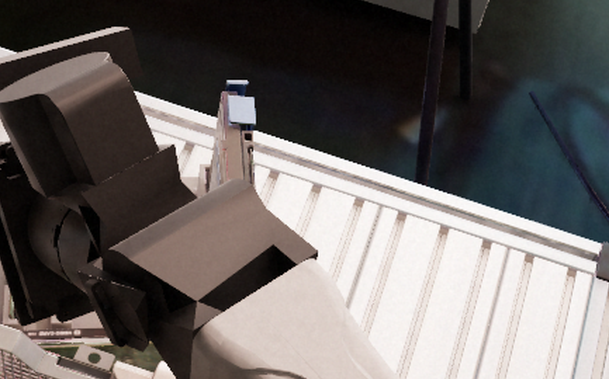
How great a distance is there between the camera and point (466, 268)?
113.3cm

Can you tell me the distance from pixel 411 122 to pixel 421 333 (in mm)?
1245

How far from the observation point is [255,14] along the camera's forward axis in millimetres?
2407

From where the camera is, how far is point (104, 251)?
56.0 cm

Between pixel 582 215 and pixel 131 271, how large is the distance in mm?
1779

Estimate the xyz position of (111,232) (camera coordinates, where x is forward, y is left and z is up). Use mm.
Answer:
(581, 85, -19)

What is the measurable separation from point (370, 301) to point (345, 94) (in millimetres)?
1239

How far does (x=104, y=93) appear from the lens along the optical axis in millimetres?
576

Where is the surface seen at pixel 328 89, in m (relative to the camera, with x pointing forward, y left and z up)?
(2.327, -0.043, 0.180)

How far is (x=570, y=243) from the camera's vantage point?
1.163 metres

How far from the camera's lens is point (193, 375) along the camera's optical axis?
0.547 meters

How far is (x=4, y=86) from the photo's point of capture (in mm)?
647

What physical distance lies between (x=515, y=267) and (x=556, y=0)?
4.914 ft

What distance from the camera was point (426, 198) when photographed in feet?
3.846

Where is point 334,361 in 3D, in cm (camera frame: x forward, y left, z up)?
(51.9, -1.2, -6.9)

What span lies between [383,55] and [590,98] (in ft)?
1.299

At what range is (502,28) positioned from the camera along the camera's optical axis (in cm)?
247.3

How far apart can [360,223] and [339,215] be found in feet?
0.066
